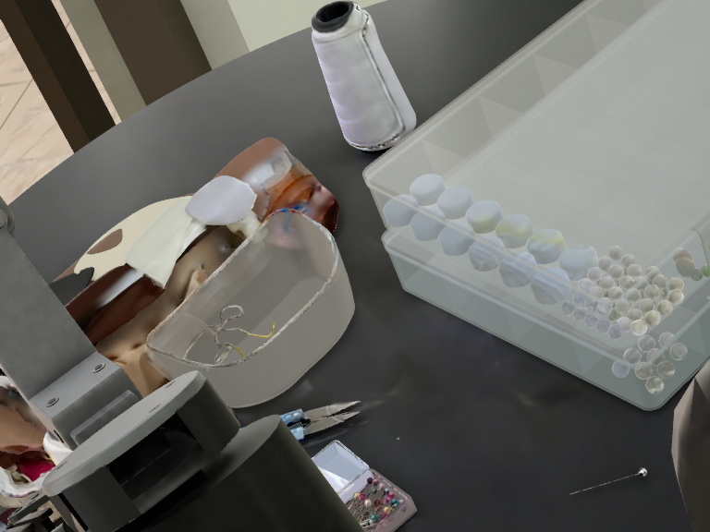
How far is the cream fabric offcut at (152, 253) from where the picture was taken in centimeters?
98.2
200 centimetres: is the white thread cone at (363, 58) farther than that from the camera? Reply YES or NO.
NO
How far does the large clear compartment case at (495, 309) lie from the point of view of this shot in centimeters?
89.1
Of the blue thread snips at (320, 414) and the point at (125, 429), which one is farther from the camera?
blue thread snips at (320, 414)
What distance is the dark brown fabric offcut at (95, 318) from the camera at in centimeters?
94.9
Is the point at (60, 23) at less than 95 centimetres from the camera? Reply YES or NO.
NO
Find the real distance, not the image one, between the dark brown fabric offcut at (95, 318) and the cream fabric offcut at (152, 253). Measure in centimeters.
6.1
